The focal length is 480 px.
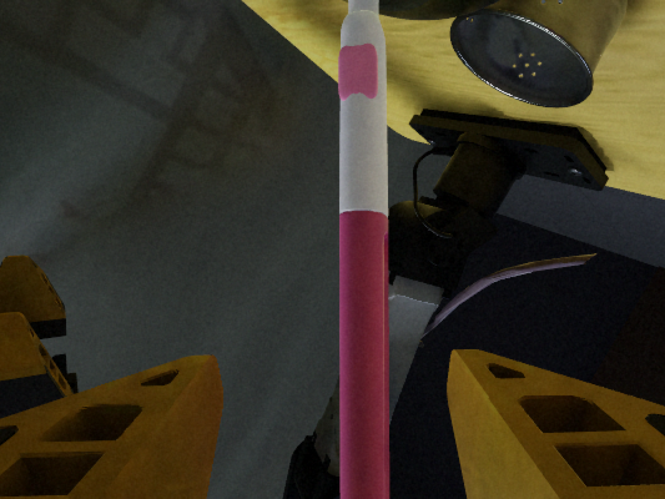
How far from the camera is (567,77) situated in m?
0.24

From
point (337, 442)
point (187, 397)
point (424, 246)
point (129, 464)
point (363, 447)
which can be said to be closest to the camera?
point (129, 464)

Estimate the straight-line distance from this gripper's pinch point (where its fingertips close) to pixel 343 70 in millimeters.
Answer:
69

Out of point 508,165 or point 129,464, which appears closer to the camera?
point 129,464

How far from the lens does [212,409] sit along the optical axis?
0.10 meters

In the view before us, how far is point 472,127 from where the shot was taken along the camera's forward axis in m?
0.43

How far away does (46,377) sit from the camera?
0.28 metres

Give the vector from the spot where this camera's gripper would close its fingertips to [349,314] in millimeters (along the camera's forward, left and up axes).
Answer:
(12, -4, 10)

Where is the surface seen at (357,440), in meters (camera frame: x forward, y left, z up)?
(0.109, -0.006, -0.044)

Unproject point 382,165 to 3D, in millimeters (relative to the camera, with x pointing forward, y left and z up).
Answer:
(115, -12, 20)

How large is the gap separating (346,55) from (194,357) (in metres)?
0.08

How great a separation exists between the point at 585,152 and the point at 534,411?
33.6 cm

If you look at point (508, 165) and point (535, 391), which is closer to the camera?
point (535, 391)

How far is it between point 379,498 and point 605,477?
0.06 meters

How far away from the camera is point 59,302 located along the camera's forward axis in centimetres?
40.2

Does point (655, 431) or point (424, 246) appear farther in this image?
point (424, 246)

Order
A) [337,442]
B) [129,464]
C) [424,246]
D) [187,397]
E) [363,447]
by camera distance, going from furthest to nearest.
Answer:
[337,442] → [424,246] → [363,447] → [187,397] → [129,464]

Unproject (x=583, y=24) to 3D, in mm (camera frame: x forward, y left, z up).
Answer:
(198, -106, 95)

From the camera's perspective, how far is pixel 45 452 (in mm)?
63

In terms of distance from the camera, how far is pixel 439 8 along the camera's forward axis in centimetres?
13.5

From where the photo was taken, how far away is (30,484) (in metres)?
0.07

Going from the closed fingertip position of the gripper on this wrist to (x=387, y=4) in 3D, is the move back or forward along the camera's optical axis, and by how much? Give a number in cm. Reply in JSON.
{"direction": "forward", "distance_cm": 5.1}

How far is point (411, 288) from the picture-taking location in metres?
0.41

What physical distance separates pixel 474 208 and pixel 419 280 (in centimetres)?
8.0

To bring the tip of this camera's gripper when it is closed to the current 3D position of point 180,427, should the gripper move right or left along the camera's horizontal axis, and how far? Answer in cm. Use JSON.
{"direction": "left", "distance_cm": 2.5}

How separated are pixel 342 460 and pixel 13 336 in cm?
24.9

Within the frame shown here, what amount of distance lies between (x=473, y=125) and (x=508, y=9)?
234mm
